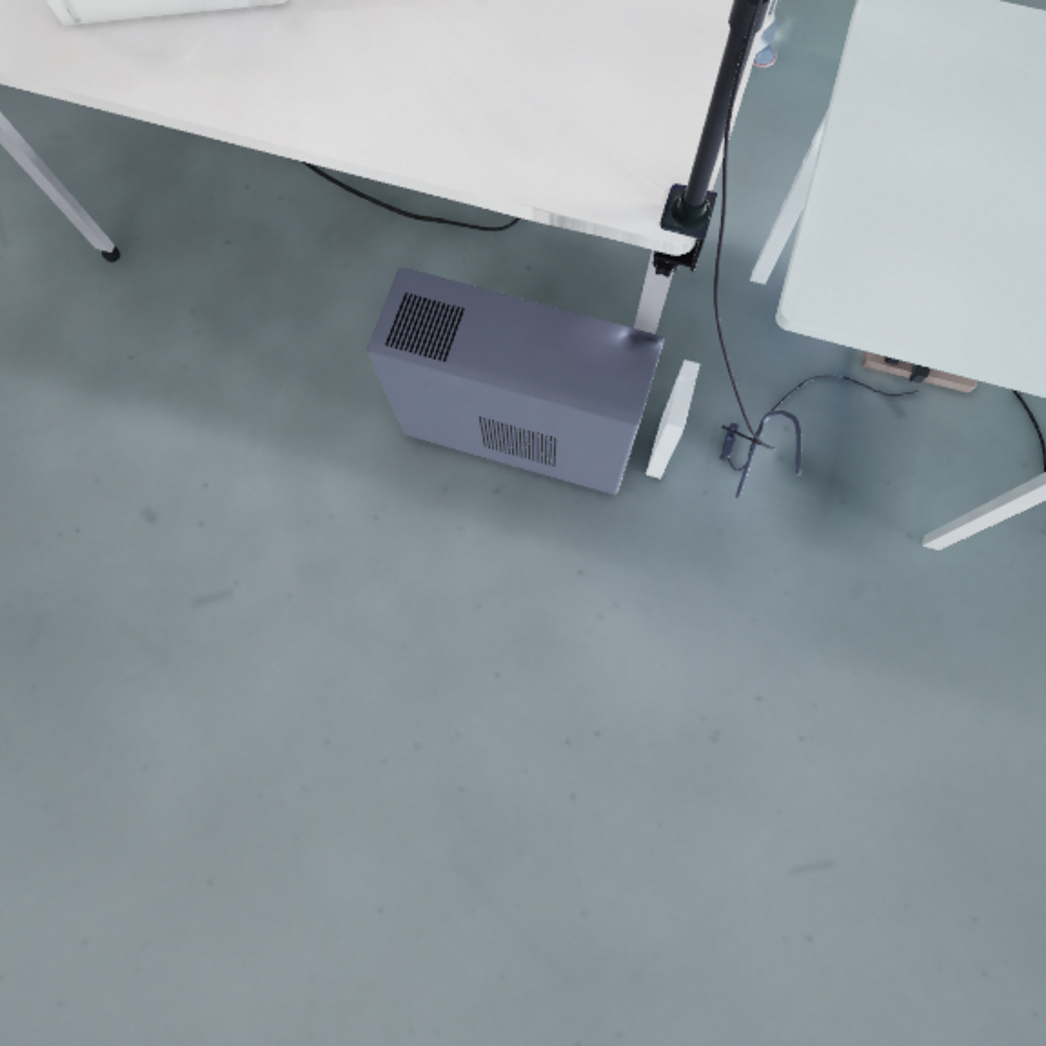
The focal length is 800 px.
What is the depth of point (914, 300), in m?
1.057
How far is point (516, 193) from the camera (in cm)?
111.4
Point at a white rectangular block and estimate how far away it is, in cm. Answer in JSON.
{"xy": [681, 402], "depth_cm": 151.0}
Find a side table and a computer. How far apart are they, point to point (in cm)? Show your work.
Side table: pixel (1010, 138), depth ≈ 111.9 cm
Computer: pixel (554, 364), depth ≈ 140.6 cm
Offset across the image ≈ 67.5 cm
Depth offset = 140.6 − 111.9 = 28.7 cm
Straight-line distance = √(offset across the image² + depth offset²) = √(67.5² + 28.7²) = 73.3 cm
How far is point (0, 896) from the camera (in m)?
1.589
